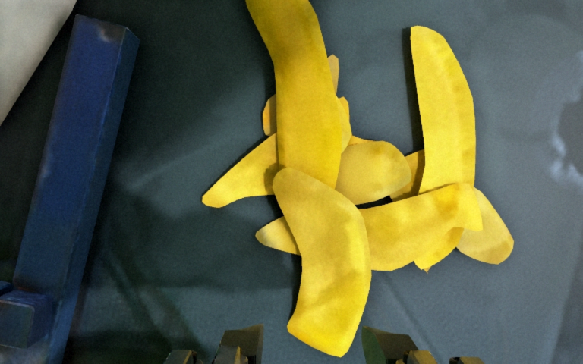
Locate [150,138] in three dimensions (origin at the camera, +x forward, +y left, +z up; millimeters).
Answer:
(287, 74, 23)

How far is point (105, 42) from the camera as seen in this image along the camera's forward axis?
0.841 ft

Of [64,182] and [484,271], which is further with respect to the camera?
[484,271]

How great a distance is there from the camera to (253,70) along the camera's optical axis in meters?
0.286

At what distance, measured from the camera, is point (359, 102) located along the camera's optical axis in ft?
0.943

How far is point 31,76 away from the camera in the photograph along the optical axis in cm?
28.5

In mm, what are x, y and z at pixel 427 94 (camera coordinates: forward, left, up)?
(279, -69, 45)

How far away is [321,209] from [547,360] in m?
0.149

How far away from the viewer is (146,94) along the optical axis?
28.6 centimetres

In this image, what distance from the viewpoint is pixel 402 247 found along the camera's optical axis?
275mm

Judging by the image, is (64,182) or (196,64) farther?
(196,64)

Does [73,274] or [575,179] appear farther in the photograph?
[575,179]

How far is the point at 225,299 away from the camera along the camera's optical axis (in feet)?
0.951

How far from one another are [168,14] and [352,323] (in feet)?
0.612

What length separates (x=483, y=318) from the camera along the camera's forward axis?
0.957 ft

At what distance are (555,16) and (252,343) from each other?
0.762 ft

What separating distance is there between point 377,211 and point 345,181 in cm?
2.2
